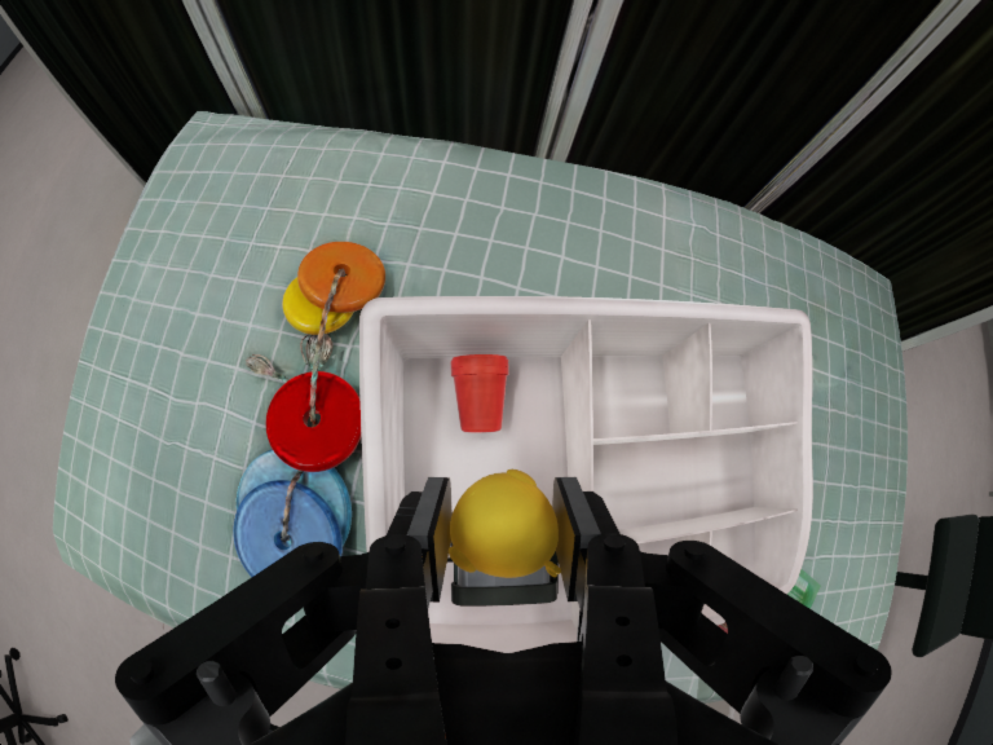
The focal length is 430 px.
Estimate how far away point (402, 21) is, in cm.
44.7
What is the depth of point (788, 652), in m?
0.05
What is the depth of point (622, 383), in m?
0.22
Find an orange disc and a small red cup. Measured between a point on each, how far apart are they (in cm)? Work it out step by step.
Orange disc: at (317, 290), depth ~ 36.4 cm
Small red cup: at (476, 387), depth ~ 18.5 cm
Difference across the image ~ 17.6 cm
Depth difference = 36.4 - 18.5 = 17.9 cm
Total distance = sqrt(difference across the image**2 + depth difference**2) = sqrt(17.6**2 + 17.9**2) = 25.1 cm
